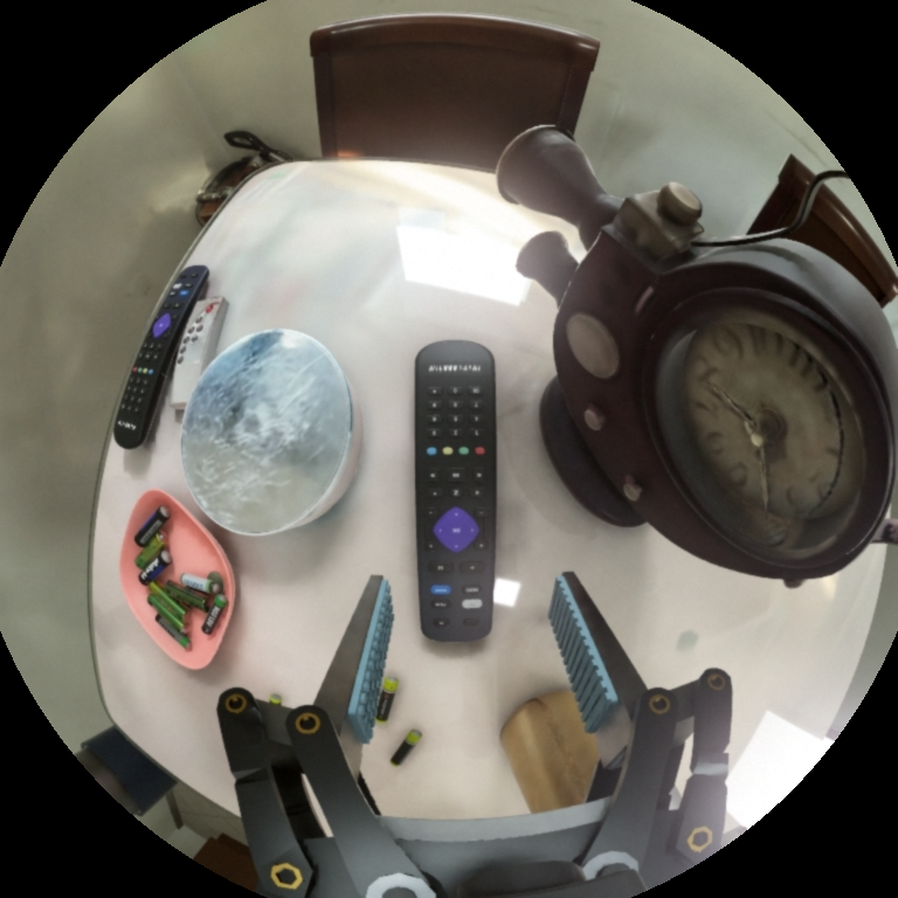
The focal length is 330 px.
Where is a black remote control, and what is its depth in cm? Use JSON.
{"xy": [467, 412], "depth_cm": 20.6}
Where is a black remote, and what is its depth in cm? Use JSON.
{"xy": [187, 287], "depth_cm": 23.4}
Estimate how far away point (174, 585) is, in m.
0.198
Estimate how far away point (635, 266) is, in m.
0.086
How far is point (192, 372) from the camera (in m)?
0.225
